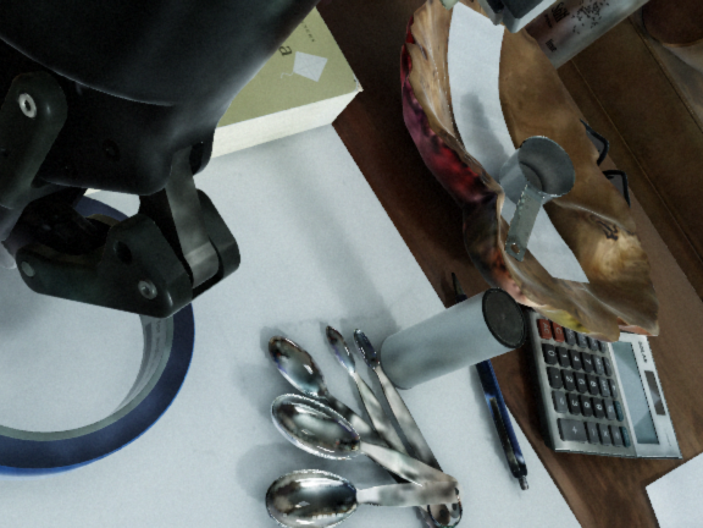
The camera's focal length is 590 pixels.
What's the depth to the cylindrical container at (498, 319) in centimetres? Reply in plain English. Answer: About 29.0 cm from the camera.
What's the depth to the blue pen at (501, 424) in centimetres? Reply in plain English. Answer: About 36.9 cm from the camera.
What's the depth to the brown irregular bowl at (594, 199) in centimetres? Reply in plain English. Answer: About 52.8 cm from the camera.
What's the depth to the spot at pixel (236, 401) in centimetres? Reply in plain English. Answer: About 27.7 cm from the camera.
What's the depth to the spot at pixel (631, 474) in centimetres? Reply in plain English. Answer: About 45.1 cm from the camera.
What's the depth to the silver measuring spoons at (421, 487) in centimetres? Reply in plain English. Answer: About 31.1 cm from the camera.
